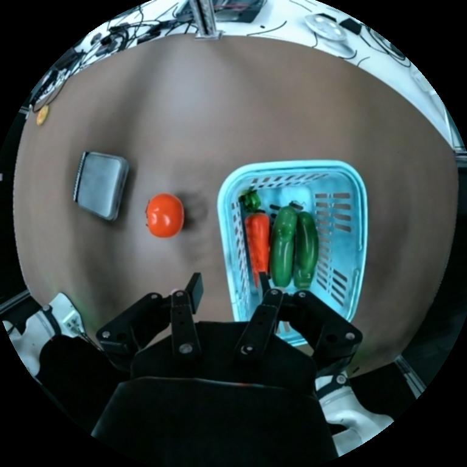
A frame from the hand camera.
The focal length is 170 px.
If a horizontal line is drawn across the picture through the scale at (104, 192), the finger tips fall below it.
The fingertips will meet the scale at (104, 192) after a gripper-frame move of 0.291 m to the left, 0.110 m up and 0.157 m forward.
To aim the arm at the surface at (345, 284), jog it 0.184 m to the right and 0.049 m down.
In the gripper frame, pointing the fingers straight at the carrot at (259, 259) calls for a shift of 0.048 m to the right and 0.032 m down.
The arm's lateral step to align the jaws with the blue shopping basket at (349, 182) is 0.159 m to the right.
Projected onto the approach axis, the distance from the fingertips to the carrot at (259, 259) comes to 0.154 m.
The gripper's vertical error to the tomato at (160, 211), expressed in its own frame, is 0.063 m up.
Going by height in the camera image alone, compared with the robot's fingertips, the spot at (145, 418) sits lower.
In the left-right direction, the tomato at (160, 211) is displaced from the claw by 0.117 m to the left.
